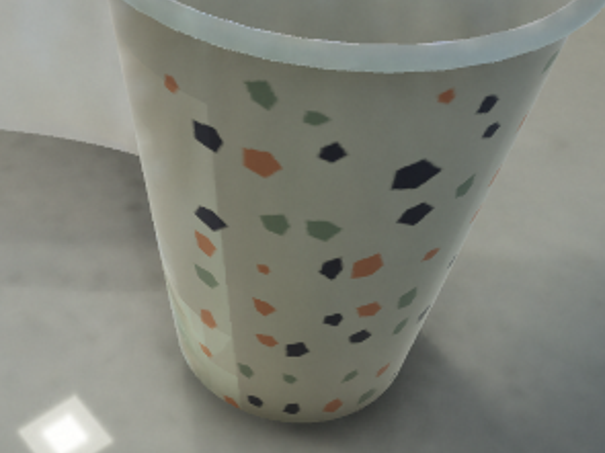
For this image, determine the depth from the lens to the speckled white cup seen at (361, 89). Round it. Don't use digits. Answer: Five inches
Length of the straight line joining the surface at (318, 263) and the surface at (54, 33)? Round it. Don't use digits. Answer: Five inches
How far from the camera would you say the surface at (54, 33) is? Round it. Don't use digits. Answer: Ten inches
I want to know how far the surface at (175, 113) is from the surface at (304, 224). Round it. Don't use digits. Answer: One inch
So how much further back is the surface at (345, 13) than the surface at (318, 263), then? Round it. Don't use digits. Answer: Two inches
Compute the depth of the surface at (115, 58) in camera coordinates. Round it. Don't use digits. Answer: Ten inches
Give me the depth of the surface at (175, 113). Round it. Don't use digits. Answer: Five inches
